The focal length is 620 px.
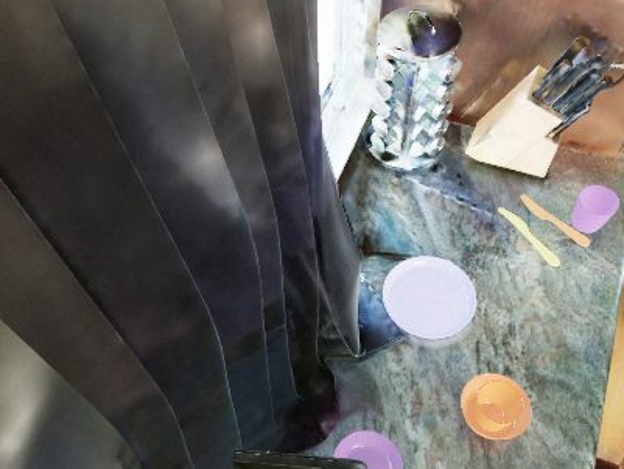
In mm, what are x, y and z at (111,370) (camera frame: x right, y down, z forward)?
(-173, 117, 520)

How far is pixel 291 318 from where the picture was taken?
3.479 feet

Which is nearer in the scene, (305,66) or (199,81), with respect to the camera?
(199,81)

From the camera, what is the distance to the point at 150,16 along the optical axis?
15.94 inches

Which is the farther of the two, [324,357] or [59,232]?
[324,357]

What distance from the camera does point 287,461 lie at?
0.791 meters

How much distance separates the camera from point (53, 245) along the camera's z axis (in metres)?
0.441

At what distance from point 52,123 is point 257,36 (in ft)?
0.868

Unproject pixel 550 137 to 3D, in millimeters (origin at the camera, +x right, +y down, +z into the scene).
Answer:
(499, -202, 1361)

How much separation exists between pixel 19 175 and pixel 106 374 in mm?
211

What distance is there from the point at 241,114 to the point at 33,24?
27.6cm

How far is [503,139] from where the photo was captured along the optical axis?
55.31 inches

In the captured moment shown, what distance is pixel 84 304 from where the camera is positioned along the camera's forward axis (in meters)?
0.436

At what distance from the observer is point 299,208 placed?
0.834 metres

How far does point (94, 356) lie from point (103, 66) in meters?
0.228

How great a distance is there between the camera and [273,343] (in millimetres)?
961

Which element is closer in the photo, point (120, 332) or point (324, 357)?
point (120, 332)

